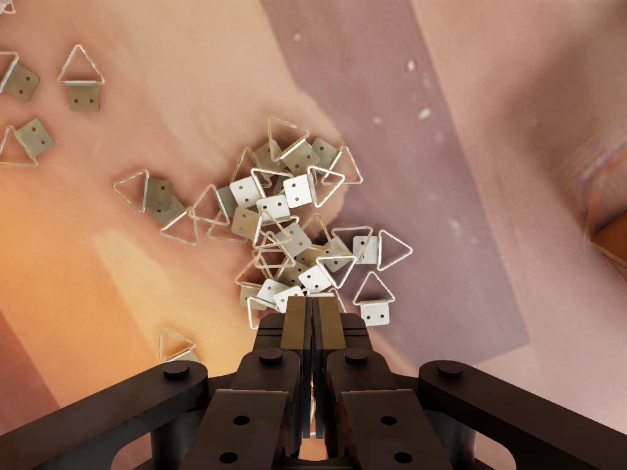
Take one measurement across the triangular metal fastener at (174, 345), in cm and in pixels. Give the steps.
Real size: about 1.9 cm
Edge pixels: (159, 345), (195, 345)
Apparent size = 195 - 159 = 36 px
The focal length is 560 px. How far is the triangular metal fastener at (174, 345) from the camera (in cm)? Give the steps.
Depth = focal length * real size / apparent size = 560 * 1.9 / 36 = 29.6 cm
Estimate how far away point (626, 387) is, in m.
0.305
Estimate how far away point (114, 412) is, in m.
0.095
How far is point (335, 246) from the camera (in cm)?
28.0
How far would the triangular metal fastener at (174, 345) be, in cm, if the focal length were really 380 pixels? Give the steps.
Depth = focal length * real size / apparent size = 380 * 1.9 / 36 = 20.1 cm
